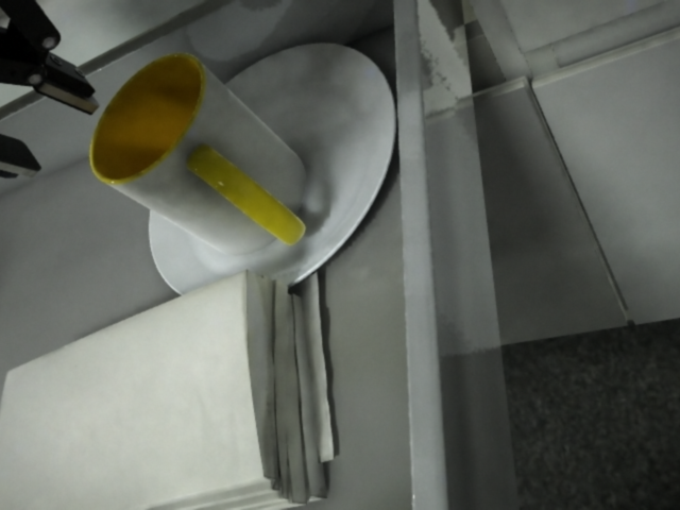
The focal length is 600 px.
Depth of the spot at pixel (446, 330) from the viewer? In metres, please. Answer in JSON.
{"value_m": 0.224}
The spot at pixel (113, 200) is it farther from camera than the spot at pixel (236, 172)? Answer in JSON.
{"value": true}
What's the distance from my viewpoint to the spot at pixel (7, 508)? In metres, please. Answer in JSON.
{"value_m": 0.328}
In this photo, does the white mug @ (223, 179) lie less than 0.7m from the point the shot was taken from? Answer in JSON.
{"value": true}
